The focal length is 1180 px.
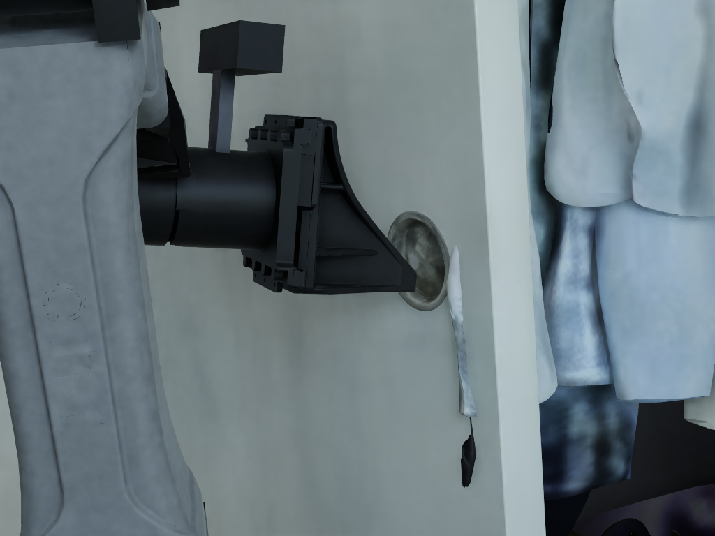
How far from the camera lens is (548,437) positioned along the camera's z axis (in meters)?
0.85

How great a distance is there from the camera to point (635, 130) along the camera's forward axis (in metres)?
0.72

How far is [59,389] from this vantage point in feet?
1.21

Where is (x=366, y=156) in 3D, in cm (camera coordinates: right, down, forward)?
(0.6, -7.3, 77.4)

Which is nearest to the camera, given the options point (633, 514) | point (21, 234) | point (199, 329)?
point (21, 234)

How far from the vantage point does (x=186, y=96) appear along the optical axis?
37.88 inches

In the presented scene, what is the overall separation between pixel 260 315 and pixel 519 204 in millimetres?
296

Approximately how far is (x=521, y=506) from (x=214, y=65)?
0.33 m

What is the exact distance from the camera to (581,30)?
28.98 inches

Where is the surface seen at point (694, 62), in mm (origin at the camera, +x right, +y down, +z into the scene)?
(202, -123, 704)

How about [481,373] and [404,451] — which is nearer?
[481,373]

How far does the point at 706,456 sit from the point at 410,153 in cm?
87.8

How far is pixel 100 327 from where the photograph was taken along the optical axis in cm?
36.3

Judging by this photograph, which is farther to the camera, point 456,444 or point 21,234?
point 456,444

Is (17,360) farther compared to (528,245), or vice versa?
(528,245)

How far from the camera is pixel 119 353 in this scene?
0.37 m

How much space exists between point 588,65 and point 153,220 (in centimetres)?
29.2

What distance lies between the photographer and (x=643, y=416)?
1.53 m

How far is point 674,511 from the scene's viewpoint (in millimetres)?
1419

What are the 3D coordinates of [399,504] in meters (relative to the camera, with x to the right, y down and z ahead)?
(0.029, 0.164, 0.818)

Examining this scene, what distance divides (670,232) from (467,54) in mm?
185

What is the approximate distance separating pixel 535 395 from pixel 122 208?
426 millimetres

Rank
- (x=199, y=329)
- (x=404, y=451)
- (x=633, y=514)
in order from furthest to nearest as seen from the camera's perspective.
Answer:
(x=633, y=514) → (x=199, y=329) → (x=404, y=451)
